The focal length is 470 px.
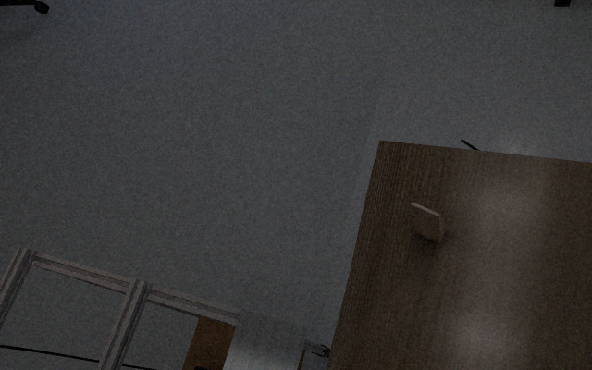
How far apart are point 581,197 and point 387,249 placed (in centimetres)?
20.5

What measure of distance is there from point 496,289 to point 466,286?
2.8 centimetres

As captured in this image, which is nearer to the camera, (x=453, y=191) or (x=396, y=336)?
(x=396, y=336)

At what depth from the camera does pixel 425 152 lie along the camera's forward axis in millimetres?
555

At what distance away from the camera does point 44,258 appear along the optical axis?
685 millimetres

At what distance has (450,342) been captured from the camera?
466 mm

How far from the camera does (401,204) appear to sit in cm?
53.7

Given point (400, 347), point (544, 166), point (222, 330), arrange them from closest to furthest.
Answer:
point (400, 347)
point (544, 166)
point (222, 330)

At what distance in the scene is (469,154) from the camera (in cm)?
53.8

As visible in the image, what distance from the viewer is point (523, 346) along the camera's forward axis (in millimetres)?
447

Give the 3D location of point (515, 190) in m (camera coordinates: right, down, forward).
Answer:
(0.237, 0.005, 0.507)

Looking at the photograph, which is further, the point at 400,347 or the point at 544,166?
the point at 544,166

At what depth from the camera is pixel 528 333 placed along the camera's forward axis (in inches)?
17.73

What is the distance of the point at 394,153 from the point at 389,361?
0.772ft

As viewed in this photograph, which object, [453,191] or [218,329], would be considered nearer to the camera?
[453,191]

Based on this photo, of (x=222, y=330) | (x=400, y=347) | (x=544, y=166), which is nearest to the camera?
(x=400, y=347)

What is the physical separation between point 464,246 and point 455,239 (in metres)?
0.012

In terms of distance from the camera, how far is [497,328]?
1.508ft

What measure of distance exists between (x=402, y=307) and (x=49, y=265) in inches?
19.74

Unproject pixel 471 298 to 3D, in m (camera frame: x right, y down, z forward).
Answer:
(0.178, 0.115, 0.477)

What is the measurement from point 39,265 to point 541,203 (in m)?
0.665

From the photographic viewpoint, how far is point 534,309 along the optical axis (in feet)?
1.500

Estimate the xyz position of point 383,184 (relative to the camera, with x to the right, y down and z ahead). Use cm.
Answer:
(10.3, -0.1, 55.3)
